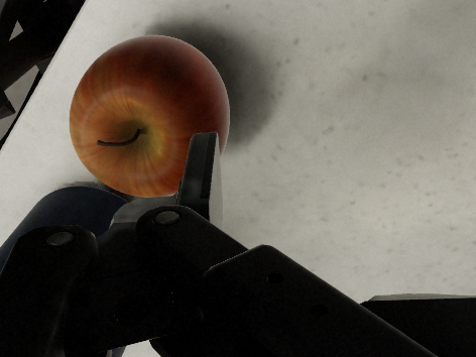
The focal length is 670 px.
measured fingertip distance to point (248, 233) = 6 inches.
